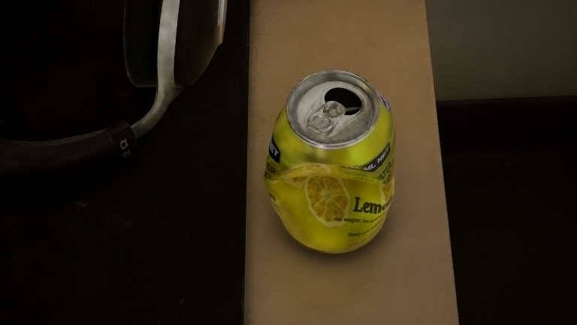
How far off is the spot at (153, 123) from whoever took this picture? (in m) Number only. 1.34
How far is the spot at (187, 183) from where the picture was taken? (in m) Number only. 1.35
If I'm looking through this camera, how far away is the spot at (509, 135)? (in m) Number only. 2.24
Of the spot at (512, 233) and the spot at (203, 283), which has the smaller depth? spot at (203, 283)
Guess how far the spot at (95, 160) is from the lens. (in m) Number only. 1.32
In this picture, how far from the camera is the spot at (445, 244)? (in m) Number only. 1.33
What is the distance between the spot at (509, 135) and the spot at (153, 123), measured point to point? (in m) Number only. 0.96
